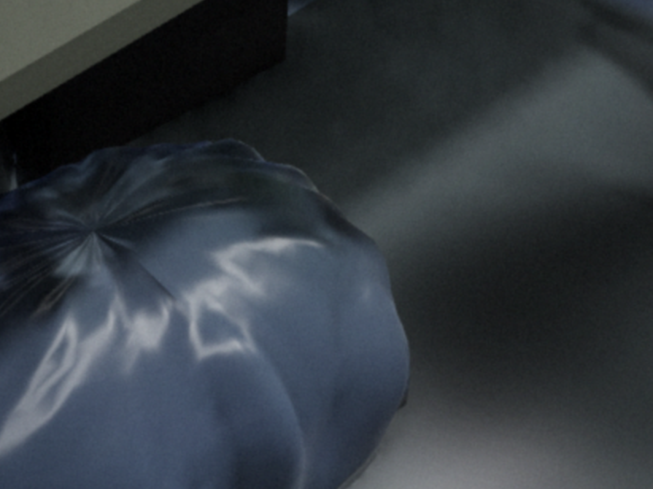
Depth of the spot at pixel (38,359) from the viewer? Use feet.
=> Roughly 5.7 feet.
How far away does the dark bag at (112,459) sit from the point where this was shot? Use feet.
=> Roughly 5.7 feet.
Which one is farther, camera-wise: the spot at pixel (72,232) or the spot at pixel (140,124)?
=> The spot at pixel (140,124).
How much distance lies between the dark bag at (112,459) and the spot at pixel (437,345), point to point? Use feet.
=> Roughly 1.0 feet.
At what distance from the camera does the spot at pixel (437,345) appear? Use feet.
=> Roughly 6.6 feet.
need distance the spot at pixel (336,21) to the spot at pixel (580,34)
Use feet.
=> Roughly 0.5 feet.
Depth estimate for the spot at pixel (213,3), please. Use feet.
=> Roughly 7.1 feet.
